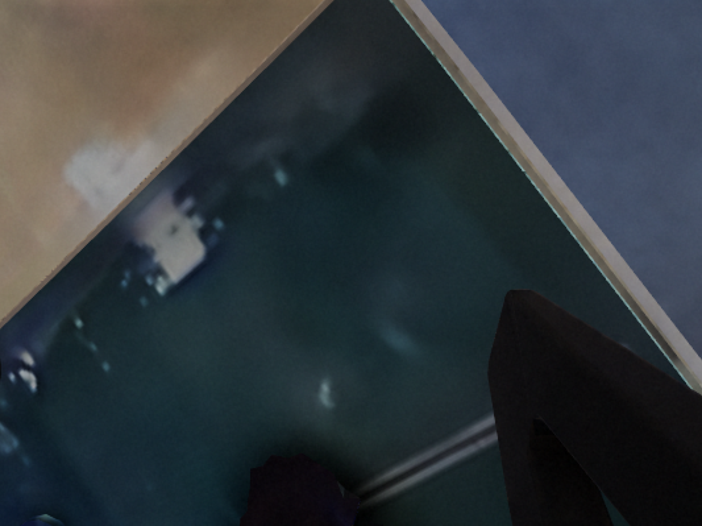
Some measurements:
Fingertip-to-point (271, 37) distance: 3.2 in.
